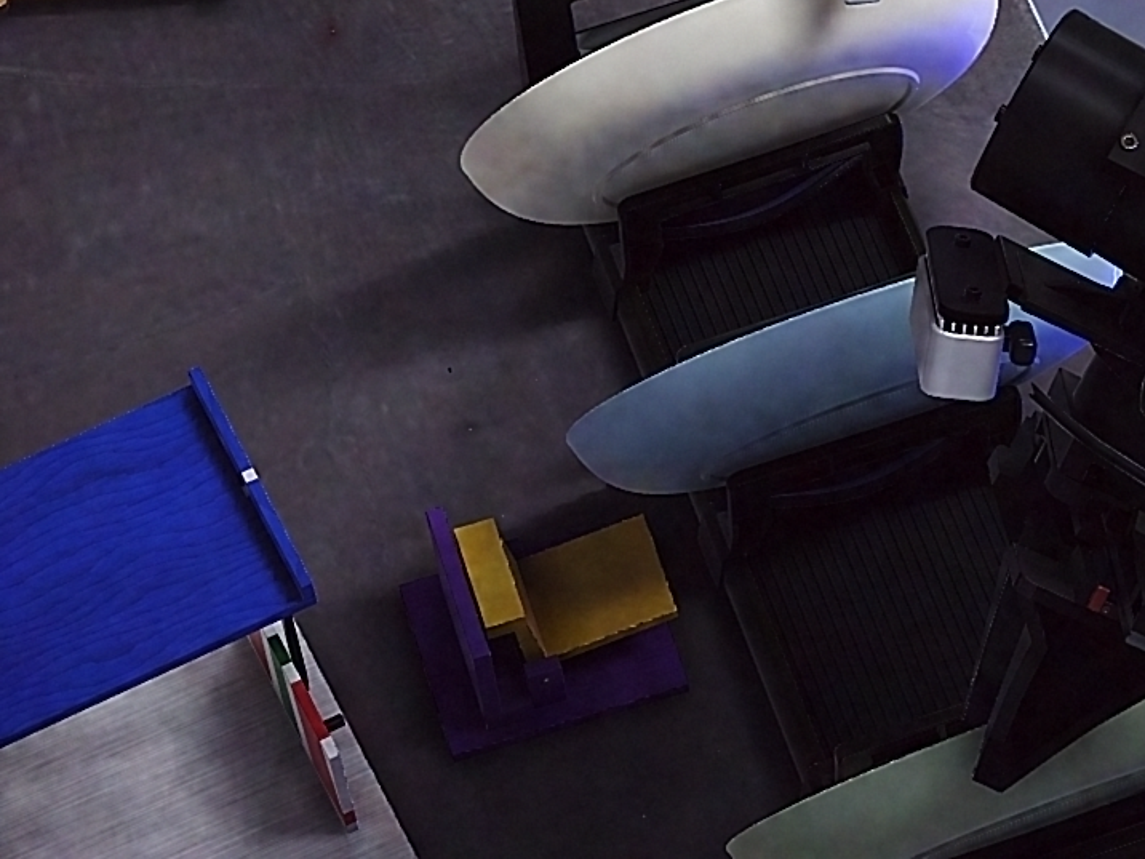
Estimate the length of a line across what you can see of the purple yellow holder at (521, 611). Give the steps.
True size ≈ 9.1 cm
Endpoints: (415, 644), (663, 569)
Size in pixels = √((663 − 415)² + (644 − 569)²) = 259 px
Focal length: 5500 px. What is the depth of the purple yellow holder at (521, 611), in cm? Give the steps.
Depth = focal length × true size / size in pixels = 5500 × 9.1 / 259 = 193.2 cm
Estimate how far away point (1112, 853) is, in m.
1.75
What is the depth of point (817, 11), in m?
1.82
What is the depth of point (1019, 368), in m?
1.84
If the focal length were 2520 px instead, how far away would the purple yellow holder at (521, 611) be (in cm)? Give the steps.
Depth = focal length × true size / size in pixels = 2520 × 9.1 / 259 = 88.5 cm
